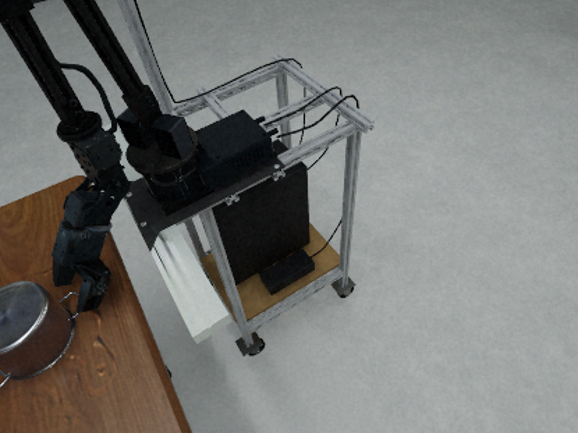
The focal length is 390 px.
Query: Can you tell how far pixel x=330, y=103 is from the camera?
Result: 73.2cm
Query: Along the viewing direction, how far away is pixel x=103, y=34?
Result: 39.6cm
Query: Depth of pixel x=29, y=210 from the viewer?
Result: 63.6cm
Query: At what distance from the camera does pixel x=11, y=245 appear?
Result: 59.1cm
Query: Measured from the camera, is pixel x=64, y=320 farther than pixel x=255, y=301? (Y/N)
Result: N
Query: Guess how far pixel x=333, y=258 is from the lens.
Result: 108.8cm
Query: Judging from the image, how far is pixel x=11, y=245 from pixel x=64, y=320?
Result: 20.4cm
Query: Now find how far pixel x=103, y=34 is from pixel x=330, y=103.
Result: 43.4cm
